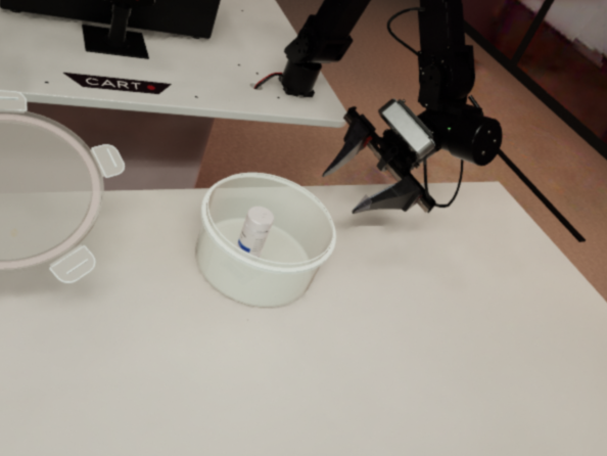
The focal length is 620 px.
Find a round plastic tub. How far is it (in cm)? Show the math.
Position in the image: (283, 283)
Opposite edges: (199, 231), (333, 250)
Size in the image = sqrt((333 - 199)^2 + (250 - 231)^2) = 135 px
Real size: about 15.0 cm
Distance = focal length * real size / size in the image = 620 * 15.0 / 135 = 68.9 cm
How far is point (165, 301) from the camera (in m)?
0.655
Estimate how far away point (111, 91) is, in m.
0.927
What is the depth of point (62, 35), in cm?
100.5
